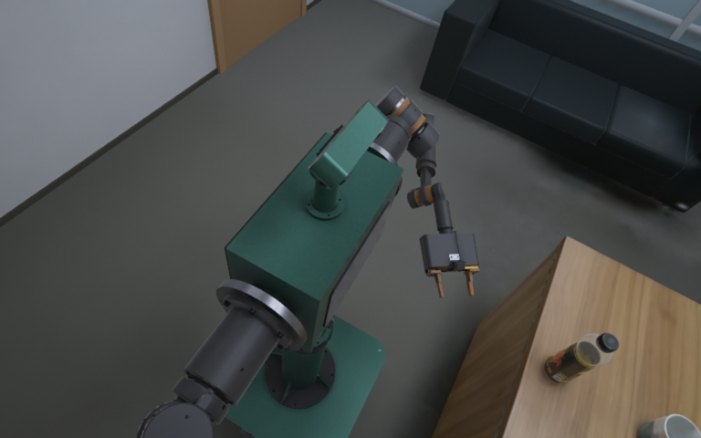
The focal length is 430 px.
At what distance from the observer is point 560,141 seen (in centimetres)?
265.0

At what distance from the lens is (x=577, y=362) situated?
3.307ft

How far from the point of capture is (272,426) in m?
1.411

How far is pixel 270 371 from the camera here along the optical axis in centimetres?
150.1

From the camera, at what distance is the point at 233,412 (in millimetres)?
1419

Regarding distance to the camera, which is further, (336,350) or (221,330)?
(336,350)

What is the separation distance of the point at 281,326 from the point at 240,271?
0.117 meters

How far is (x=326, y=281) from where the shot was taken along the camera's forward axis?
2.127 ft

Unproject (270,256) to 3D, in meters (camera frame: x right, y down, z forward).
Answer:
(-0.123, 0.059, 0.660)

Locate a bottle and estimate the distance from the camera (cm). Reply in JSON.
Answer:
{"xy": [590, 356], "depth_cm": 96.4}

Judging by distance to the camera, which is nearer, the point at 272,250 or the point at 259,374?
the point at 272,250

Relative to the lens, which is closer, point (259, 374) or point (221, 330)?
point (221, 330)

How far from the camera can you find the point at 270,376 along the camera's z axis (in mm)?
1492

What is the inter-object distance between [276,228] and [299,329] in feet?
0.539

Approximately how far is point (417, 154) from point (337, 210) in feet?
1.271

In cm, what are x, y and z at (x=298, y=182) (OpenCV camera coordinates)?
(-9.2, -6.4, 75.3)

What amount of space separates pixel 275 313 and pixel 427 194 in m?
0.659

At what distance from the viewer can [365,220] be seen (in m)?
0.725
